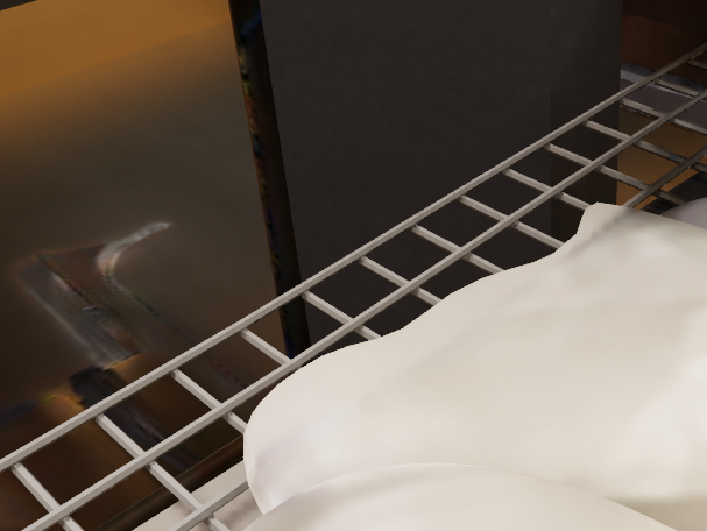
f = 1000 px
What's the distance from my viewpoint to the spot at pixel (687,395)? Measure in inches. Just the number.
8.0
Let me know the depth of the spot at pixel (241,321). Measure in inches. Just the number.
11.9
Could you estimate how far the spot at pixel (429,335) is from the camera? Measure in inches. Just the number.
9.0
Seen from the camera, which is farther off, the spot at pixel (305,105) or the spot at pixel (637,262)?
spot at pixel (305,105)
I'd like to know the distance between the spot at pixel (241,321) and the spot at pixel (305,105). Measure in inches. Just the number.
8.1
